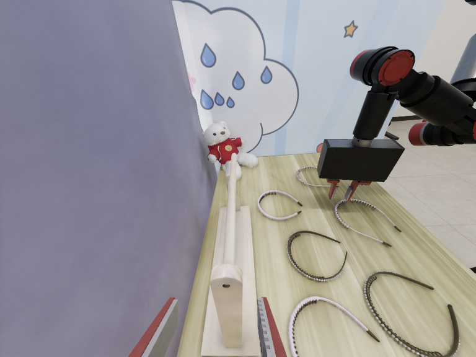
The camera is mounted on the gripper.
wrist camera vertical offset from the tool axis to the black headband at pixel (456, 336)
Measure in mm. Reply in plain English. Target offset 155 mm down.
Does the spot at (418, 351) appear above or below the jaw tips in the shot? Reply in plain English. In the shot, the spot at (418, 351) is below the jaw tips.
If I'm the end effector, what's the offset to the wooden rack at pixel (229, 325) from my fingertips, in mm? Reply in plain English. It's 3 mm to the right, 89 mm down and 95 mm forward.
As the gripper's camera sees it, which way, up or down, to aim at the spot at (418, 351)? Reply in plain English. In the picture, down.
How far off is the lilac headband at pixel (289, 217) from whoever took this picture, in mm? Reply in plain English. The camera is 480 mm from the lilac headband at pixel (289, 217).
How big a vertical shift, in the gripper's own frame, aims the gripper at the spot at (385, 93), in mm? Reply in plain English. Go 256 mm up.
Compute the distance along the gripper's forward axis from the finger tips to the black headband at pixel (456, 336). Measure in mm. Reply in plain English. 153 mm more.
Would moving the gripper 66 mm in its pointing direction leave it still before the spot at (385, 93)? Yep.
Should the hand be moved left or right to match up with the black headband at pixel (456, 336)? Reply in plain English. I'd say right.
